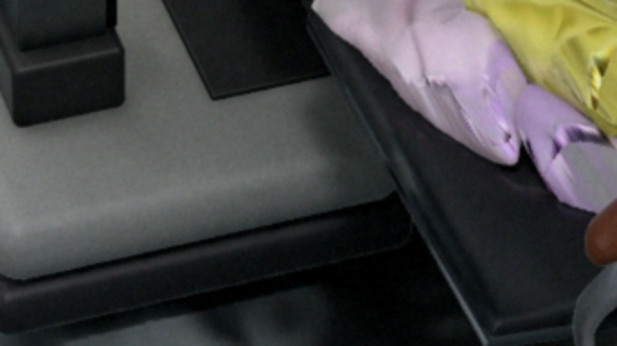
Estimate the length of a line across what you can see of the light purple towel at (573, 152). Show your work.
Actual size ≈ 7.8 cm
Edges: (550, 189), (593, 121)
Size in pixels = √((593 − 550)² + (189 − 121)²) = 80 px
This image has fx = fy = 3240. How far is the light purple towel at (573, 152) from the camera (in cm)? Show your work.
Depth = focal length × actual size / size in pixels = 3240 × 7.8 / 80 = 315.9 cm
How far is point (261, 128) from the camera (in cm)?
353.6
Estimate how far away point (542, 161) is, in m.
3.084
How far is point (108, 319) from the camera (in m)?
3.587
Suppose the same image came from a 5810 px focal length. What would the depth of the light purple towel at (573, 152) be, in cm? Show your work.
Depth = focal length × actual size / size in pixels = 5810 × 7.8 / 80 = 566.5 cm
